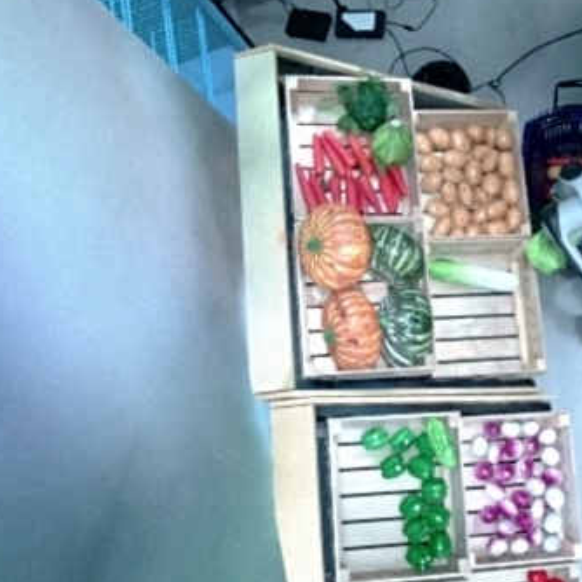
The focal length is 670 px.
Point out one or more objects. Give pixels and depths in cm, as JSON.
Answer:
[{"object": "orange pumpkin", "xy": [344, 323], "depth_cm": 176.9}, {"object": "broccoli", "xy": [375, 103], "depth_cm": 204.7}]

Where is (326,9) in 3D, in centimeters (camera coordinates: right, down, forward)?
(17.8, -126.4, 325.9)

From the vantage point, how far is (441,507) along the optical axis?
5.829ft

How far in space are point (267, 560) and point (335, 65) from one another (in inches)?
55.17

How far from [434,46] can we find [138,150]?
1.82 m

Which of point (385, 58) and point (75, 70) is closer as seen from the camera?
point (75, 70)

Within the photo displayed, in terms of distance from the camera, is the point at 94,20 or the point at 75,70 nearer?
the point at 75,70

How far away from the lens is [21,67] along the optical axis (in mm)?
1342

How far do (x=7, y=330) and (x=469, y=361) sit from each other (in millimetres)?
1516

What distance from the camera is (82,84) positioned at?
59.35 inches

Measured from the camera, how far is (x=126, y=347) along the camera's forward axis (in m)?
1.34

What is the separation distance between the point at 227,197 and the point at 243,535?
96.3 centimetres

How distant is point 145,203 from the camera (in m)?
1.58

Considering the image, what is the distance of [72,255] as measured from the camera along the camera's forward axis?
1288 mm

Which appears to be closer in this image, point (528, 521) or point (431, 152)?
point (528, 521)

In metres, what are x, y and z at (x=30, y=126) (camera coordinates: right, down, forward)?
(-0.456, -0.284, 1.306)

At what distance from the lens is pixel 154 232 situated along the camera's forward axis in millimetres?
1574

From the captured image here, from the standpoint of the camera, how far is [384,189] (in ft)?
6.70
